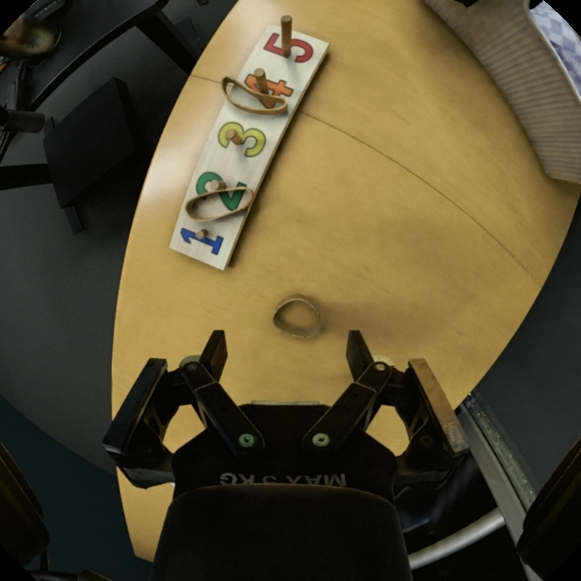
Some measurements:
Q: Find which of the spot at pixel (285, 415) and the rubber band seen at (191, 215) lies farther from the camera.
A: The rubber band seen at (191, 215), I'd say.
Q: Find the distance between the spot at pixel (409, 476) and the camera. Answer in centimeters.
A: Maybe 7.6 cm.
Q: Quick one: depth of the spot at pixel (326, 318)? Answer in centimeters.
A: The camera is 25.0 cm from the spot at pixel (326, 318).
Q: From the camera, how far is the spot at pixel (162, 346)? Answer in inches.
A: Estimated at 10.4 in.
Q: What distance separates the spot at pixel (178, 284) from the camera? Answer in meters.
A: 0.238 m from the camera.
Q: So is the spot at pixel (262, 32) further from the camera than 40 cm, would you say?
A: No
